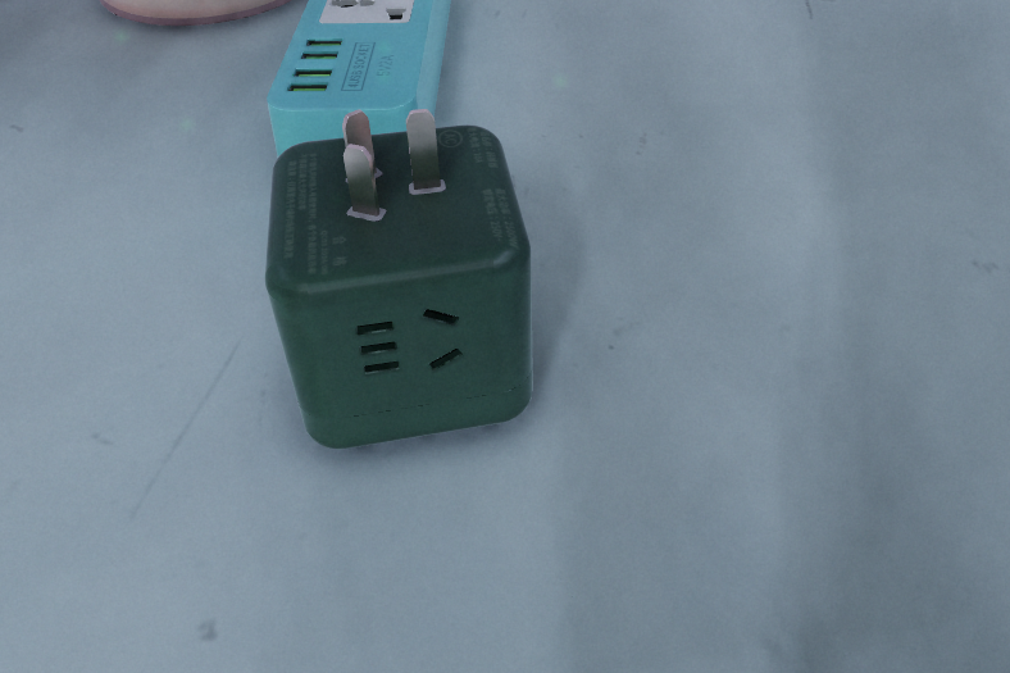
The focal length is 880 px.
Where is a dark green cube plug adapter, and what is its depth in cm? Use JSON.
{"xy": [417, 241], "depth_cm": 19.1}
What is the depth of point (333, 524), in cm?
20.2
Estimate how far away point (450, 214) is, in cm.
19.8
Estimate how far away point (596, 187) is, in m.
0.303
